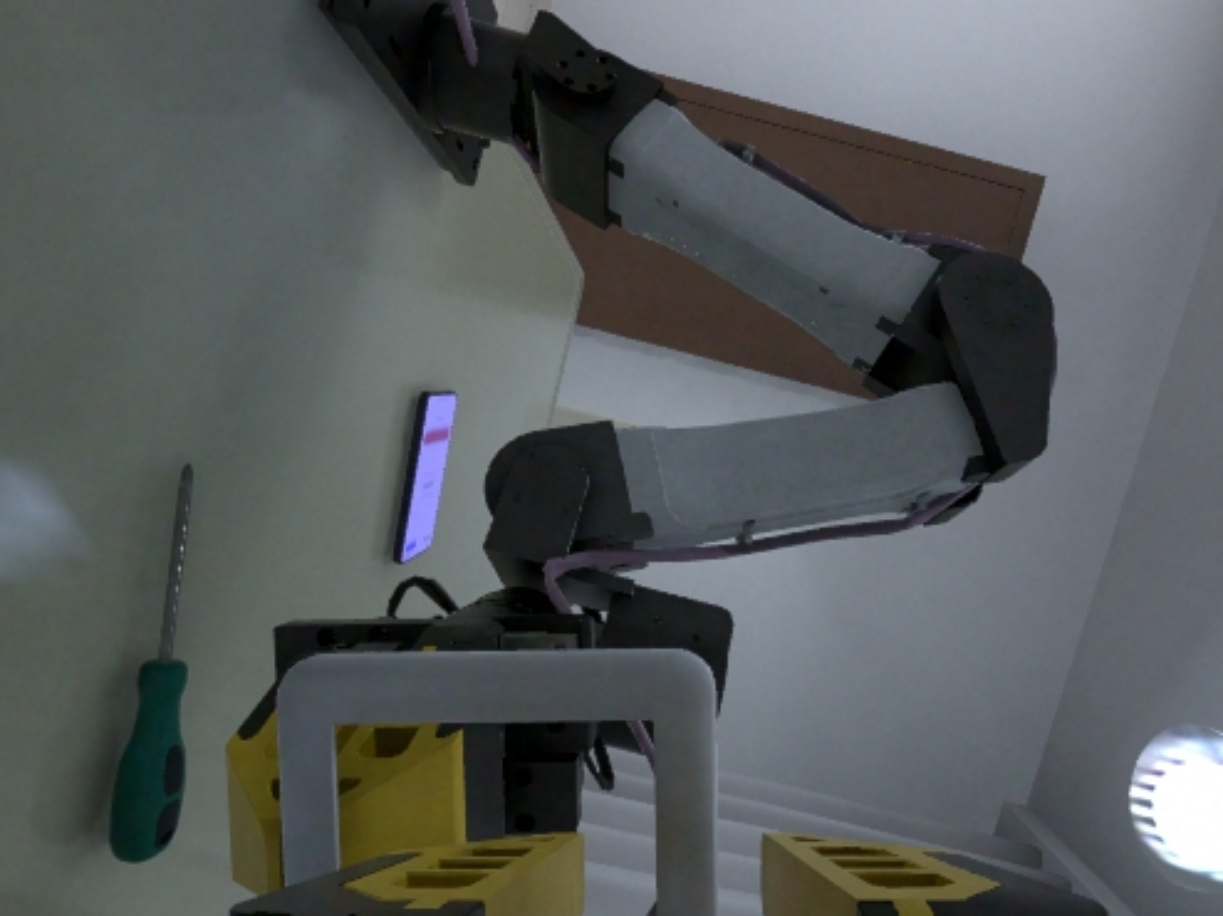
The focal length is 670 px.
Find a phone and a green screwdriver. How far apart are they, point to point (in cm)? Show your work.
Phone: pixel (427, 414), depth ≈ 57.8 cm
Green screwdriver: pixel (144, 768), depth ≈ 32.3 cm
Gap across the image ≈ 21.7 cm
Depth gap = 57.8 - 32.3 = 25.5 cm
Distance = √(gap across the image² + depth gap²) = √(21.7² + 25.5²) = 33.5 cm
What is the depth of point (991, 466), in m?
0.331
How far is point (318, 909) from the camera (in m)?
0.066
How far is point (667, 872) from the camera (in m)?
0.132
